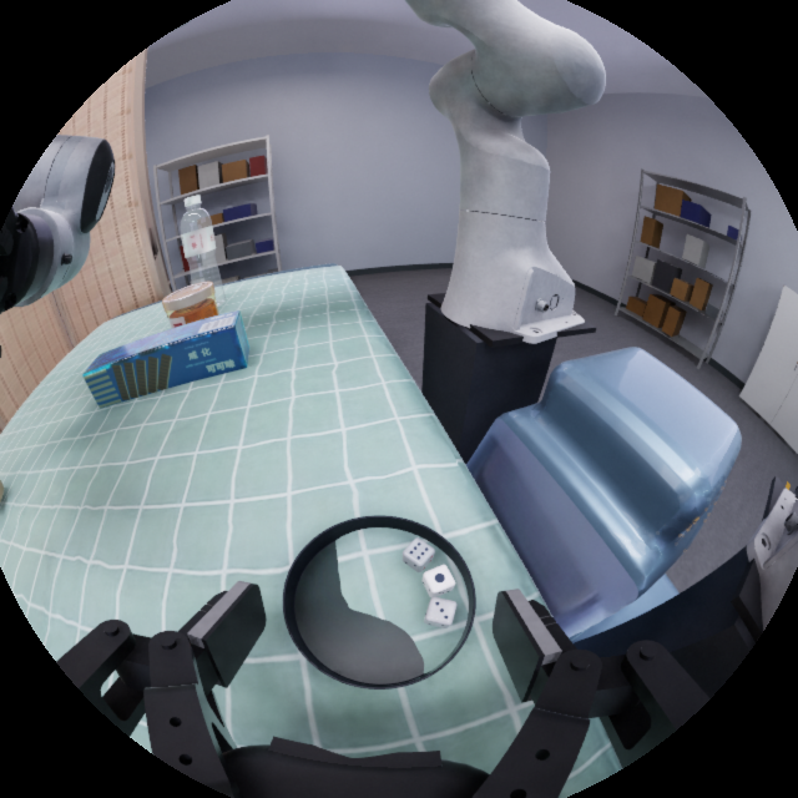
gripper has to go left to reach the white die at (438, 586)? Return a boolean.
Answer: false
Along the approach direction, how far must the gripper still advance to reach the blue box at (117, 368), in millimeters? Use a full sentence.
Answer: The axial distance from the jaws to the blue box at (117, 368) is 118 mm.
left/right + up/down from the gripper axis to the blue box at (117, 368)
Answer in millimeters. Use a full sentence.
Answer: To center the blue box at (117, 368) on the tool axis, the gripper moves 287 mm left and 113 mm up.
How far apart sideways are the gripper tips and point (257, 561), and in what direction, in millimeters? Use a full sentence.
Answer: Lining my fingers up with point (257, 561) takes a sideways move of 66 mm left.
